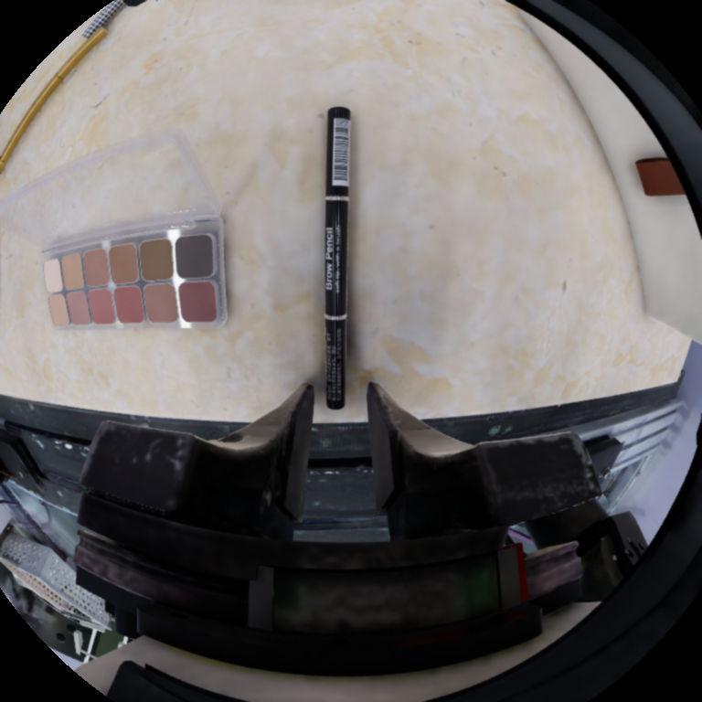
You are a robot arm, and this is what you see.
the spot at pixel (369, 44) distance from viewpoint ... 8.3cm.
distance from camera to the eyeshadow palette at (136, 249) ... 10.6cm.
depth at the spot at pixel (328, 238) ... 11.4cm.
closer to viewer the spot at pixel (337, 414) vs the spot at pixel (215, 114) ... The spot at pixel (215, 114).
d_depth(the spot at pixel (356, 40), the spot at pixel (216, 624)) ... 6.0cm.
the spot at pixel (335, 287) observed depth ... 12.2cm.
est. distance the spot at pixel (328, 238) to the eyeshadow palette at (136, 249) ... 9.2cm.
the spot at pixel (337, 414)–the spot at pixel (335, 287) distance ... 7.3cm.
